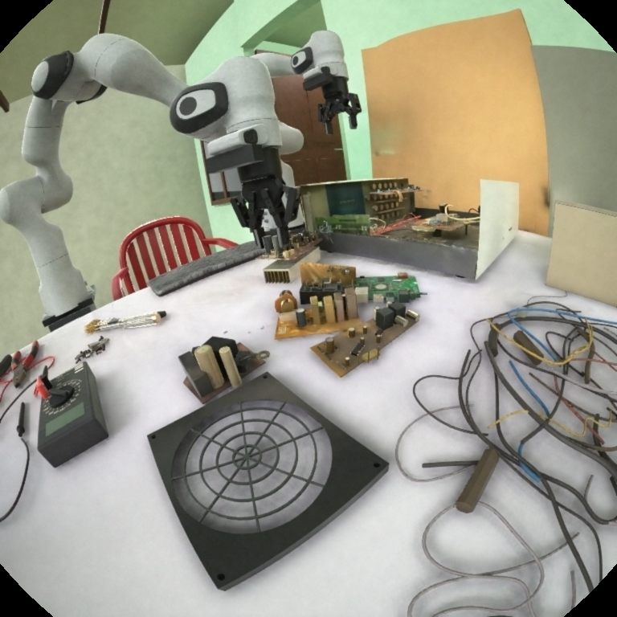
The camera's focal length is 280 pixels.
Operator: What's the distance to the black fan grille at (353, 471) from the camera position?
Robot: 14.5 cm
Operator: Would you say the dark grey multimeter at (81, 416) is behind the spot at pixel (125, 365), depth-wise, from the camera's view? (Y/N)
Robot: N
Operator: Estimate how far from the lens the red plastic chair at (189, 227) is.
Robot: 115.2 cm
